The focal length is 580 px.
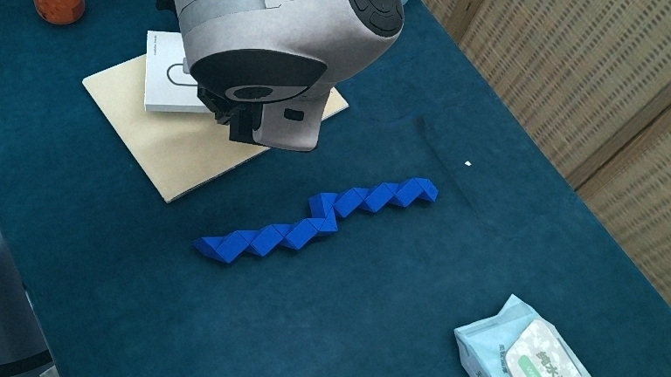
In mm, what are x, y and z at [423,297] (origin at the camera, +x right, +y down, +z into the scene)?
(109, 135, 726)

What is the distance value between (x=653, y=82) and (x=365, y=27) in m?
0.83

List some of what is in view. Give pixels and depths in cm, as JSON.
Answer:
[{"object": "blue snake puzzle", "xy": [225, 247], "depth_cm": 67.9}]

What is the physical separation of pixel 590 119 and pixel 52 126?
1.01 metres

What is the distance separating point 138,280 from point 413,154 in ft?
1.32

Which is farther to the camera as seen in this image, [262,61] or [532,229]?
[532,229]

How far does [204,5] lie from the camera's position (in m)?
0.44

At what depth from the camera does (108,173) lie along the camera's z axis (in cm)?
72.3

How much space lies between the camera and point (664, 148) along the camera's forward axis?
1099 mm

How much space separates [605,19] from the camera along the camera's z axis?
1107mm

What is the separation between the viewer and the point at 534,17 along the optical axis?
1.26 m

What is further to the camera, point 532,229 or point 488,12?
point 488,12

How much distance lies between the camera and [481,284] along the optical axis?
2.460 ft

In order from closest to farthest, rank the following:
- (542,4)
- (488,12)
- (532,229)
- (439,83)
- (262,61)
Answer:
(262,61) < (532,229) < (439,83) < (542,4) < (488,12)

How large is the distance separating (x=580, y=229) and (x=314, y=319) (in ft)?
1.33

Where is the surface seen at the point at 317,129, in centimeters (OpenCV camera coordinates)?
(-1.8, -6.0, 58.9)

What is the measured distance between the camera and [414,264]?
29.32 inches

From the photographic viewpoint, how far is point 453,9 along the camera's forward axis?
1.47 meters
